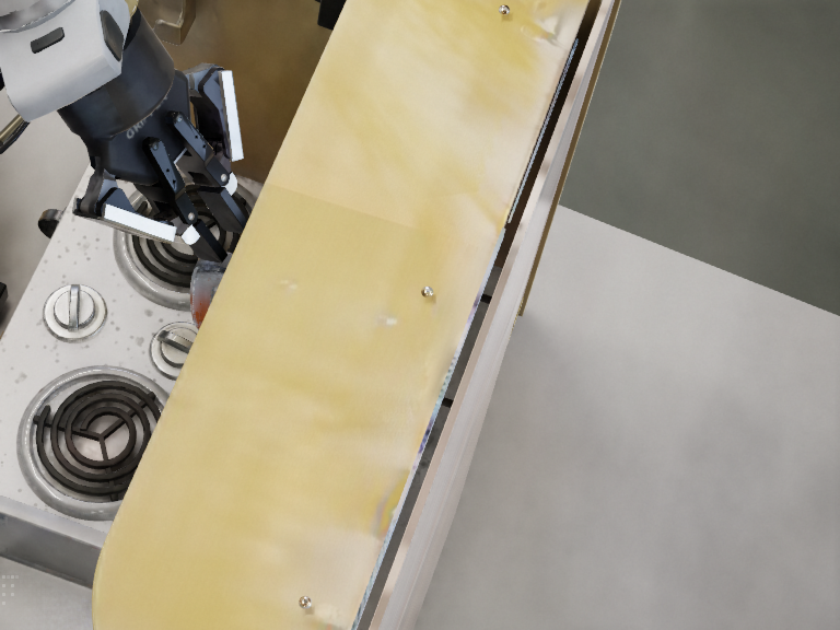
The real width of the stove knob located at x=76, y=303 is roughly 3 cm.
